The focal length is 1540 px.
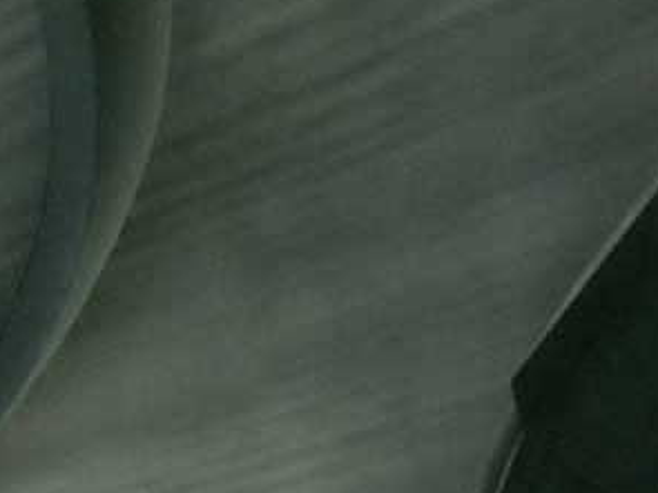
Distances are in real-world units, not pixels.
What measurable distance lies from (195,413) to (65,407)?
0.016 m

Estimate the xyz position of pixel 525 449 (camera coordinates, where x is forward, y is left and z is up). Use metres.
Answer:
(0.094, -0.012, -0.013)

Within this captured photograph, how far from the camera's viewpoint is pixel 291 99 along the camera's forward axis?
0.156 metres

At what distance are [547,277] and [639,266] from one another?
57mm

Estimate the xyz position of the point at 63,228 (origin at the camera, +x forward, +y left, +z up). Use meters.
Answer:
(0.134, 0.023, 0.001)

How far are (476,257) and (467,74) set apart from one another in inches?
0.69

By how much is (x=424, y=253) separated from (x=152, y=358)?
0.033 m

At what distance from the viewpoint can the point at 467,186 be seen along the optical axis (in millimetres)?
150

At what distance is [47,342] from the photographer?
0.141 m

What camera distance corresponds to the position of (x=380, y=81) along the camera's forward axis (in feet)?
0.497

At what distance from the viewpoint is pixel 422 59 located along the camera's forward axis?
15.0 centimetres

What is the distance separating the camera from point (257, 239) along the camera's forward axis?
159 millimetres

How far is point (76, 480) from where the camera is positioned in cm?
17.2

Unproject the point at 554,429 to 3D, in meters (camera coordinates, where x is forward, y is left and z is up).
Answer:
(0.094, -0.014, -0.011)

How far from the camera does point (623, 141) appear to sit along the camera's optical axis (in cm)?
14.3

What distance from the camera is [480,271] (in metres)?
0.150
